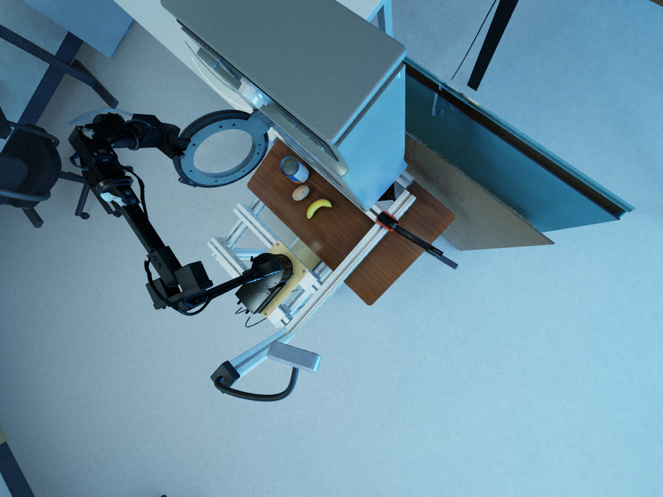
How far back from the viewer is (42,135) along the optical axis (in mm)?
1564

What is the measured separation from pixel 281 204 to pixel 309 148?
45.6 cm

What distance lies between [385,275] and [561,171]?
46.4 centimetres

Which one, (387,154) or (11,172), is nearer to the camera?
(387,154)

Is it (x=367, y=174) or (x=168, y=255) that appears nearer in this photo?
(x=168, y=255)

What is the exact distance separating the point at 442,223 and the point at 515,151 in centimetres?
24.7

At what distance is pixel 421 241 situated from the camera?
26.79 inches

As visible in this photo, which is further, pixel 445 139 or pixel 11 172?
pixel 11 172

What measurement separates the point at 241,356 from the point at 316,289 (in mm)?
294

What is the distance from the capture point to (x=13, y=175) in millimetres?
1462

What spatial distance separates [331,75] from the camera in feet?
1.063

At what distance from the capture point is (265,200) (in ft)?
2.923

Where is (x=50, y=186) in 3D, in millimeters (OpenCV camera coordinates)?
(-1793, -399, 1640)

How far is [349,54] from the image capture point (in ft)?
1.046

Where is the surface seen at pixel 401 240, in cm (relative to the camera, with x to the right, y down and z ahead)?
(20.8, -2.4, 76.6)

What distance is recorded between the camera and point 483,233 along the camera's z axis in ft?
2.697

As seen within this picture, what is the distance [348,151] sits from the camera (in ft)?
1.174
